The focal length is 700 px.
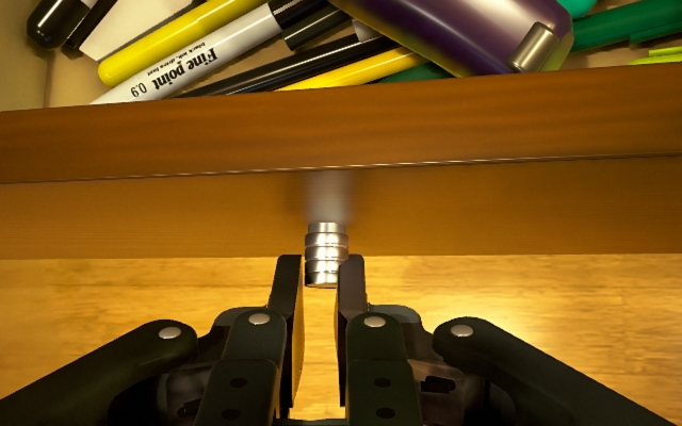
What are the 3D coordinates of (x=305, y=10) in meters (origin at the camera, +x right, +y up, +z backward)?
(-0.013, 0.074, -0.253)

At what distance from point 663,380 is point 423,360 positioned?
1077 millimetres

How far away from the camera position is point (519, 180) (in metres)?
0.135

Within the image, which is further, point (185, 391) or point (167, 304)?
point (167, 304)

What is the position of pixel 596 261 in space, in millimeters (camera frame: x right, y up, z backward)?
(415, -79, -1136)

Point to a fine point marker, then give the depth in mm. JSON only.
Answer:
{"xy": [151, 81], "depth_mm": 262}

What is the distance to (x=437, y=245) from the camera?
0.718 feet

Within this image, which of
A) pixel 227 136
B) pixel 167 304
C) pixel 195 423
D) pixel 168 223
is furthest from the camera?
pixel 167 304

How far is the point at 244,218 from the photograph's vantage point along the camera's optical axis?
0.183m

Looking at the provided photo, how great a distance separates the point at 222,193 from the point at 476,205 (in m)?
0.057

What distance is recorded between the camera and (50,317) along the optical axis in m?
1.378

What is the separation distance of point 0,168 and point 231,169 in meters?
0.054

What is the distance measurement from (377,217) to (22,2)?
0.617 feet

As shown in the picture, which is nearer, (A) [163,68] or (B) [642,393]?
(A) [163,68]

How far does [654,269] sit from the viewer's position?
3.646 ft

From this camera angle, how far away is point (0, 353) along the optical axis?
4.570ft

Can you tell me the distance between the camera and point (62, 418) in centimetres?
12.2

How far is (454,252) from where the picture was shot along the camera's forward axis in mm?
234
